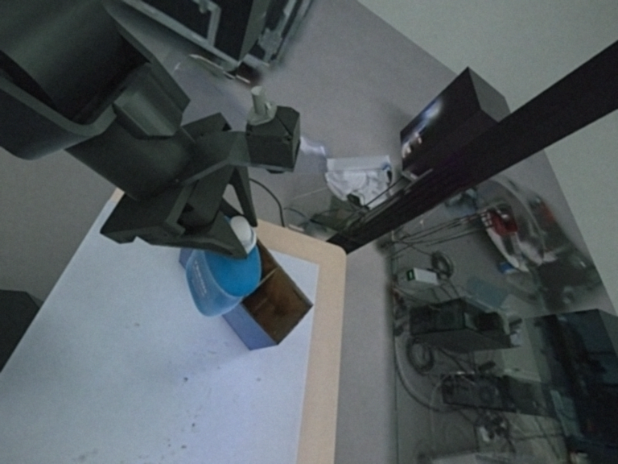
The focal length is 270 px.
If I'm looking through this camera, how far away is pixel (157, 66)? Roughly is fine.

16 centimetres.

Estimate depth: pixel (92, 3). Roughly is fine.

13 centimetres.

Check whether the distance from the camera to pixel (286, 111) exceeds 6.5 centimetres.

Yep.

